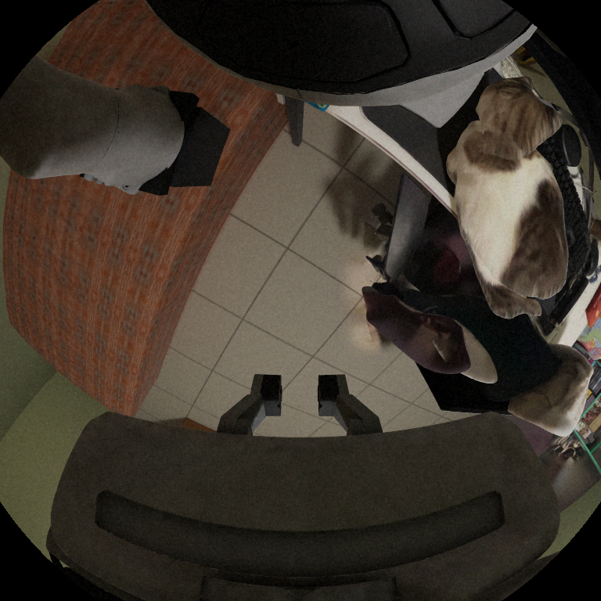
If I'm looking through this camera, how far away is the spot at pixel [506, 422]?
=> ~7.5 cm.
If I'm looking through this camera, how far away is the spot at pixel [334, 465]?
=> ~7.2 cm.
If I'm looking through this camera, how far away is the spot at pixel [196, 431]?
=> ~8.4 cm.
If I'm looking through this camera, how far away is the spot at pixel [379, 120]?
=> ~29.7 cm.
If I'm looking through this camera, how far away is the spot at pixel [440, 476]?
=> ~6.2 cm.
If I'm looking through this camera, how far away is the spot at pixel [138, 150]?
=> ~22.5 cm.
